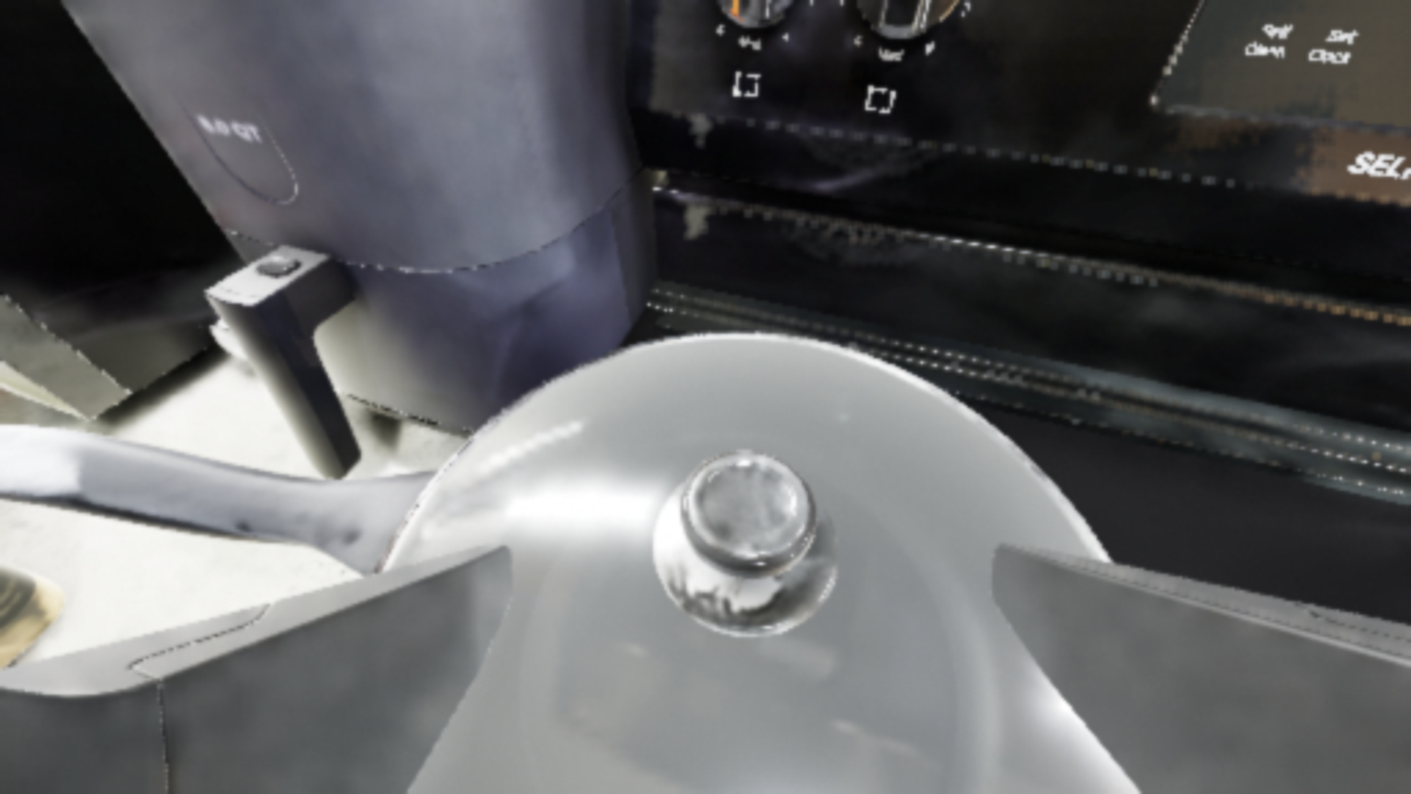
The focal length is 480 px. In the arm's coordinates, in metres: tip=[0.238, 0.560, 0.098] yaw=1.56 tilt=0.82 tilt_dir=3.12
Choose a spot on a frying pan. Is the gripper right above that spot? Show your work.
Frying pan: at (78, 464)
Where the gripper would land: (733, 667)
Offset right in the image ≈ -0.248 m
Offset up in the image ≈ 0.069 m
Image right, in the arm's axes = (cos(yaw), sin(yaw)) = (cos(1.56), sin(1.56)) = (0.011, 1.000)
Image up, in the arm's axes = (-sin(yaw), cos(yaw)) = (-1.000, 0.011)
Move = offset right × image right + offset up × image up = -0.248 × (0.011, 1.000) + 0.069 × (-1.000, 0.011) = (-0.072, -0.247) m
New position = tip + move = (0.238, 0.560) + (-0.072, -0.247) = (0.166, 0.313) m
Distance to move = √((-0.072)² + (-0.247)²) = 0.257 m
Lined up (within 0.02 m)? 0.257 ≥ 0.02, so no
